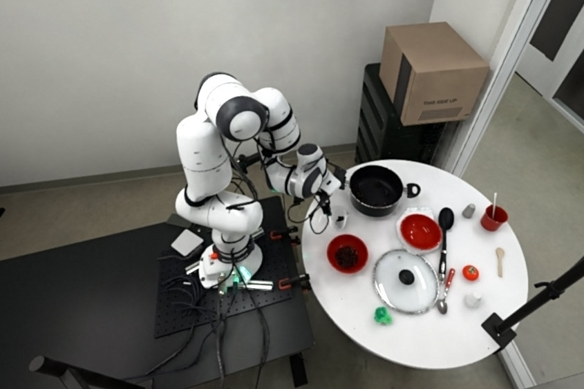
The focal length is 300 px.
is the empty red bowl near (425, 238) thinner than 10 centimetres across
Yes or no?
no
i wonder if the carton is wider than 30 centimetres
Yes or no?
yes
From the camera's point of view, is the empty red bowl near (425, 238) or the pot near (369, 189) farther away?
pot
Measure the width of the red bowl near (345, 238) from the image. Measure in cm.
16
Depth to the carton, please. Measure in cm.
129
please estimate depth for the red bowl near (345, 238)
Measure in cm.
126
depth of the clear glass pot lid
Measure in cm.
112
